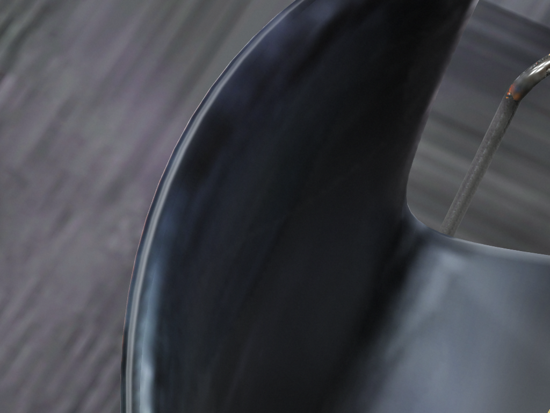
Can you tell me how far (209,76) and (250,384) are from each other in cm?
90.1

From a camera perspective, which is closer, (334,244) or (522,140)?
(334,244)

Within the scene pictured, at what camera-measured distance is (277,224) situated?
1102 millimetres

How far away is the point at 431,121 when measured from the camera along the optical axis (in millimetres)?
1962

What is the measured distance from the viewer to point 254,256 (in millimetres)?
1082

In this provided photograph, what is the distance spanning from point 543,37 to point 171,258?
3.544 ft

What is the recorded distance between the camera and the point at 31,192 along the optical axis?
1927 mm

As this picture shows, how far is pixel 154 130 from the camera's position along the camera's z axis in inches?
77.14

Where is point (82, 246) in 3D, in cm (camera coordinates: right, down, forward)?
(-18.3, 3.7, 189.9)

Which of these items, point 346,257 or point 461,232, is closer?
point 346,257

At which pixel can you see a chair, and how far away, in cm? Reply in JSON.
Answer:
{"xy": [516, 89], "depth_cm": 147.0}

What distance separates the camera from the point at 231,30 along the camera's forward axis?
2.014m

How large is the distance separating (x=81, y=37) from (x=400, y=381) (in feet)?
2.554

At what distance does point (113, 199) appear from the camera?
1.923 metres

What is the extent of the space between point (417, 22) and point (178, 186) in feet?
0.683

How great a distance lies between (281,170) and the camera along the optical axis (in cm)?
108.6

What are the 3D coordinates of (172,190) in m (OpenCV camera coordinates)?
(-0.051, -0.008, 1.004)

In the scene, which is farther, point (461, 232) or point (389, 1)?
point (461, 232)
